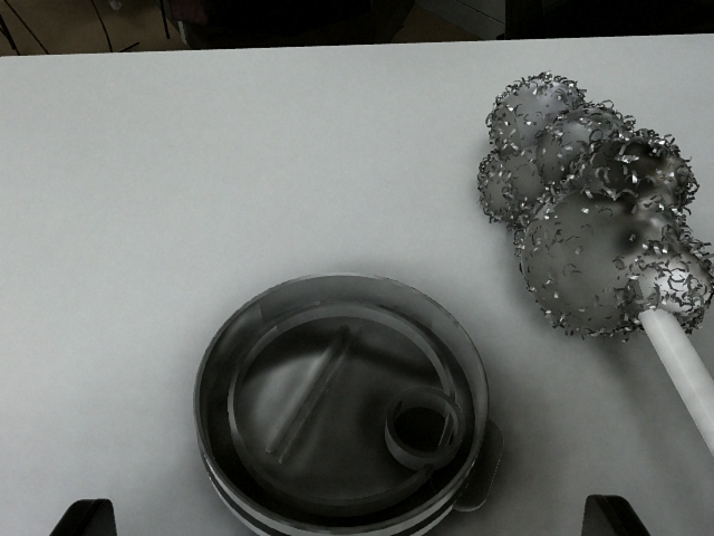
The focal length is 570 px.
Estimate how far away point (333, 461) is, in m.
0.155
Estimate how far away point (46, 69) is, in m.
0.301
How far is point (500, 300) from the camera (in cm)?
20.3
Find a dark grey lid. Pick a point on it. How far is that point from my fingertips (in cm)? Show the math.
Where the fingertips would meet: at (350, 487), depth: about 12.1 cm
Dark grey lid: at (353, 401), depth: about 16.7 cm
Ahead = object depth - fingertip depth = 16.7 - 12.1 = 4.6 cm
Right of the fingertips: about 0.0 cm
Down from the fingertips: about -0.7 cm
Straight-line distance = sqrt(ahead^2 + right^2 + down^2) = sqrt(4.6^2 + 0.0^2 + (-0.7)^2) = 4.7 cm
